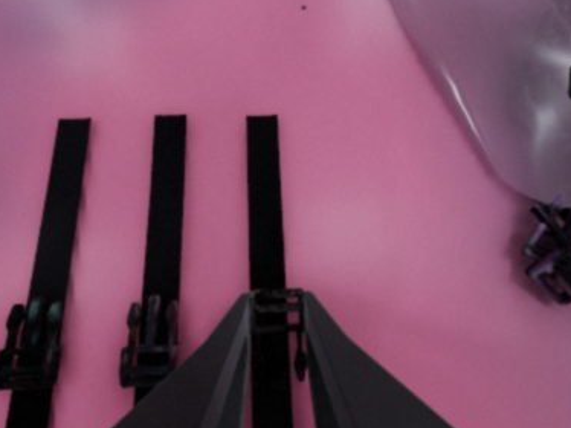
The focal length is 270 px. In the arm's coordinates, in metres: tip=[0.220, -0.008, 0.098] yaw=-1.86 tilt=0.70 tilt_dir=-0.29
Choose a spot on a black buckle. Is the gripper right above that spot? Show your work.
Black buckle: at (16, 320)
Spot straight below the gripper: (276, 300)
Offset right in the image ≈ -0.111 m
Offset up in the image ≈ -0.004 m
Image right, in the arm's axes = (cos(yaw), sin(yaw)) = (cos(-1.86), sin(-1.86)) = (-0.285, -0.958)
Image up, in the arm's axes = (-sin(yaw), cos(yaw)) = (0.958, -0.285)
Move = offset right × image right + offset up × image up = -0.111 × (-0.285, -0.958) + (-0.004) × (0.958, -0.285) = (0.028, 0.107) m
Goal = tip + move = (0.220, -0.008) + (0.028, 0.107) = (0.248, 0.099) m
Distance to move = √(0.028² + 0.107²) = 0.111 m
Lined up (within 0.02 m)? 0.111 ≥ 0.02, so no
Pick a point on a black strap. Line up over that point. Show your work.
Black strap: at (264, 132)
Spot straight below the gripper: (276, 300)
Offset right in the image ≈ -0.005 m
Offset up in the image ≈ 0.085 m
Image right, in the arm's axes = (cos(yaw), sin(yaw)) = (cos(-1.86), sin(-1.86)) = (-0.285, -0.958)
Image up, in the arm's axes = (-sin(yaw), cos(yaw)) = (0.958, -0.285)
Move = offset right × image right + offset up × image up = -0.005 × (-0.285, -0.958) + 0.085 × (0.958, -0.285) = (0.083, -0.019) m
Goal = tip + move = (0.220, -0.008) + (0.083, -0.019) = (0.303, -0.027) m
Distance to move = √(0.083² + (-0.019)²) = 0.085 m
Lined up before moving (within 0.02 m)? 0.085 ≥ 0.02, so no
